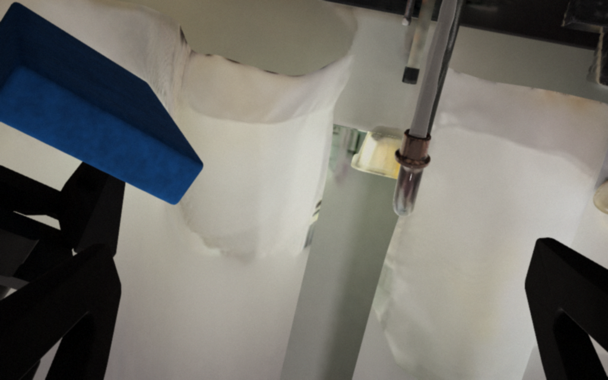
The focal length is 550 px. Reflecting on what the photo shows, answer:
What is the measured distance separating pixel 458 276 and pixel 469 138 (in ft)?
0.44

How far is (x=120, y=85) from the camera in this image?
0.783 feet

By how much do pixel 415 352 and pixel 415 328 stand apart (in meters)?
0.03

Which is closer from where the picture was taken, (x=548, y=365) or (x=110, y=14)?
(x=548, y=365)

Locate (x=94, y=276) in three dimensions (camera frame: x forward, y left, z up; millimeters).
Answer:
(108, 41, -17)

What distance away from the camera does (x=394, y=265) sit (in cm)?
57.5

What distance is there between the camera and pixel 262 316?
0.61 metres

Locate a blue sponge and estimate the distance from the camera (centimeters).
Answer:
(120, 131), 19.2 centimeters

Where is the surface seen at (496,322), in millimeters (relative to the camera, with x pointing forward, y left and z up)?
(536, -186, -128)

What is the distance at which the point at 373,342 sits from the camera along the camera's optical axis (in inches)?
23.91

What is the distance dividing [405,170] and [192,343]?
33.3 centimetres

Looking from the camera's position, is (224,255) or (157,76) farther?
(157,76)

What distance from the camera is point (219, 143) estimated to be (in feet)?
1.67

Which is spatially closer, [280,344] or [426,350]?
[426,350]

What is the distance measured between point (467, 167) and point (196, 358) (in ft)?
1.12

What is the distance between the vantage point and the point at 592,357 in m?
0.10

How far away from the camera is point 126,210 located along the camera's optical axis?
667mm

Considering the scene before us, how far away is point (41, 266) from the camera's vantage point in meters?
0.28
